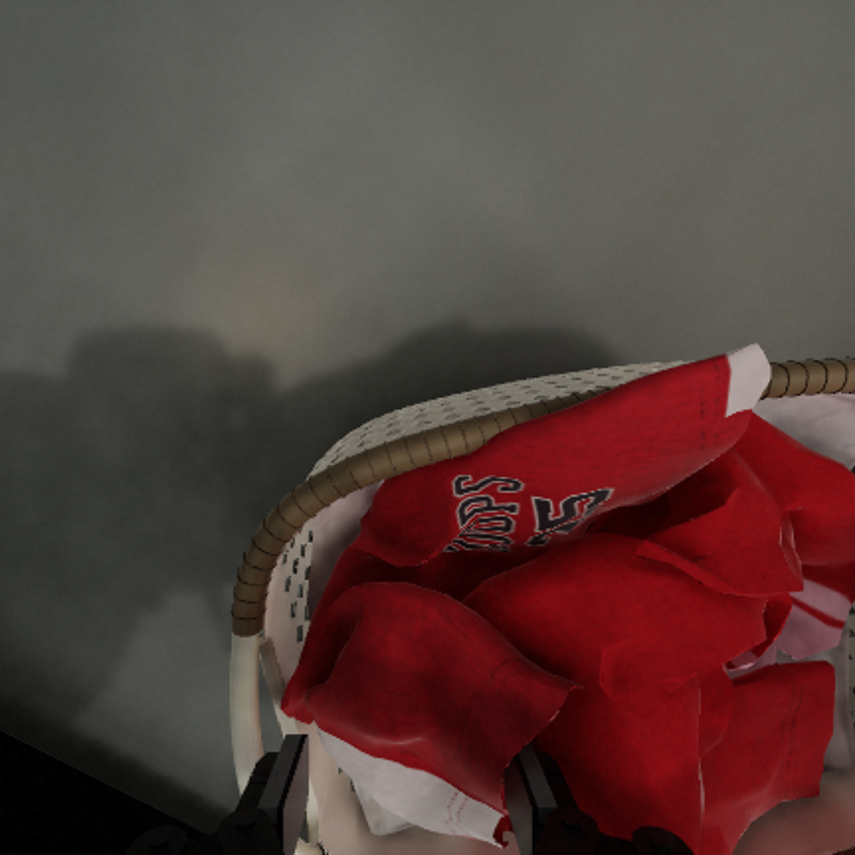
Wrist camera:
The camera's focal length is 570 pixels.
### Tool tip moves 1.8 inches along its heading. Still short of the surface at (762, 828) afterwards?
yes

### Which ways, and how much each, should the gripper shift so its fingertips land on the surface at (705, 840)? [inches]
right 4.8 / down 2.5 / forward 2.2

### Forward distance along the tool axis, fingertips to the surface at (80, 458)? [inches]
4.8

### on the wrist cam picture how far up or down is the surface at (762, 828) from where the fingers aim
[inches]
down 3.2

### Relative to my fingertips, how far to the side is the surface at (80, 458)? [inches]
left 6.7

### how much do we shift the wrist sideways to center the fingers on the surface at (762, 828)
[inches]
right 6.5

### Homework: in the wrist camera image, how far above or below the gripper axis is the surface at (80, 458)? [inches]
up 3.5

